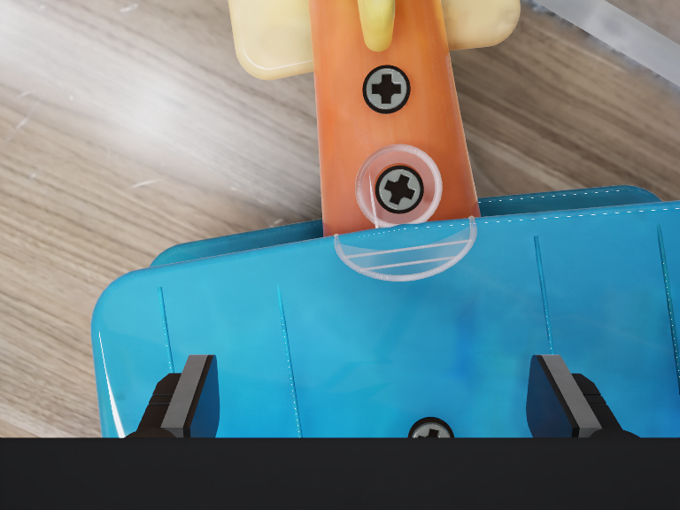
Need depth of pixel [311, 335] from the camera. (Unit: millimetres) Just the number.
271

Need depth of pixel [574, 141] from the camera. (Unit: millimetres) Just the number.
386

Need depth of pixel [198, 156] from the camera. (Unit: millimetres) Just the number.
391

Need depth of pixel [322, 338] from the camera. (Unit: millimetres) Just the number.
271

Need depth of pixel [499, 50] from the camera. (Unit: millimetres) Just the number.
371

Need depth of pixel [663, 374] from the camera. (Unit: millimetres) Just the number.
265

